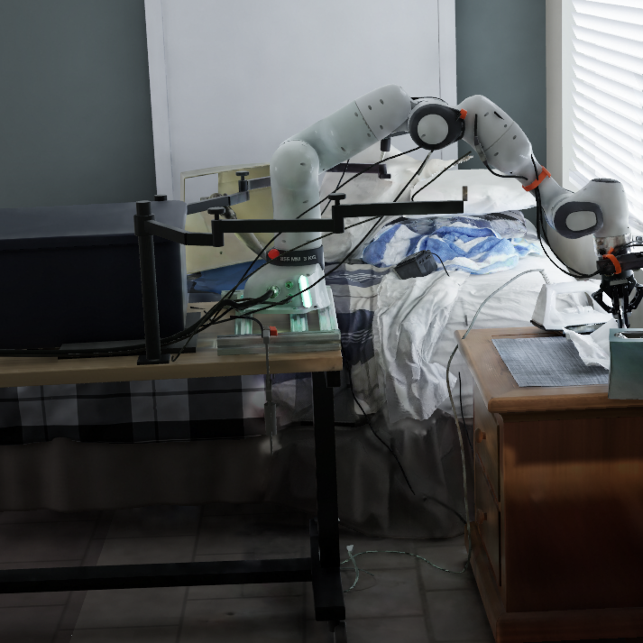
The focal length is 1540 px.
How far does the drawer at pixel (490, 518) lie from the point of view of this shot?
[A] 2.55 meters
[B] 5.23 meters
[C] 3.65 meters
[D] 7.48 meters
Answer:
[C]
Looking at this photo, what's the depth of the spot at pixel (175, 642)?
[A] 3.64 meters
[B] 2.47 meters
[C] 1.68 meters
Answer:
[A]
what depth is the tissue box at pixel (628, 380) at
[A] 5.34 meters
[B] 3.27 meters
Answer:
[B]
Give me the direct distance from the spot at pixel (175, 642) to the drawer at pixel (490, 518).
[A] 0.80 meters
[B] 0.39 meters
Answer:
[A]
How far into the scene is the spot at pixel (46, 307), counting from the camera?
[A] 3.48 meters
[B] 1.68 meters
Answer:
[A]
What's the distance to the spot at pixel (513, 199) from the camera position?
[A] 8.19 meters
[B] 14.43 meters
[C] 25.42 meters
[D] 4.65 meters
Answer:
[D]
Determine whether the spot at pixel (52, 497) is positioned farther from the camera than the spot at pixel (550, 513).
[A] Yes
[B] No
Answer:
[A]
